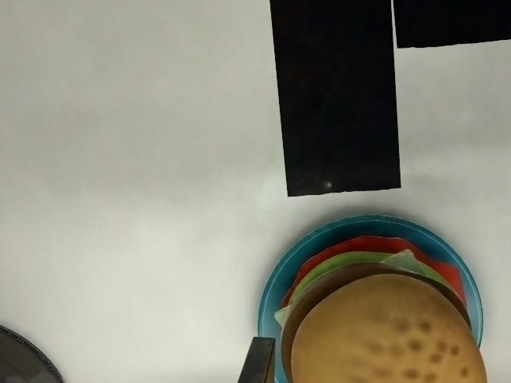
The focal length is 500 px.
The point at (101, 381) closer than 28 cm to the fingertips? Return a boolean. True
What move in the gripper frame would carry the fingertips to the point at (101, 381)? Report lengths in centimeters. 13.0 cm left, then 4.3 cm down, then 5.7 cm forward
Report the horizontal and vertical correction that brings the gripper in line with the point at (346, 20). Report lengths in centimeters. 1.8 cm left, then 11.8 cm up
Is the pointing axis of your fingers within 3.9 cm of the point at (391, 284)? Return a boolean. True
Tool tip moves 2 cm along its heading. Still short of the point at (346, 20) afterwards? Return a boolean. True
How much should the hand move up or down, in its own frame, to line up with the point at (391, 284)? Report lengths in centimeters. 2.3 cm up
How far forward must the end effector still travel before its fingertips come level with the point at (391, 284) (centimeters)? 0.5 cm
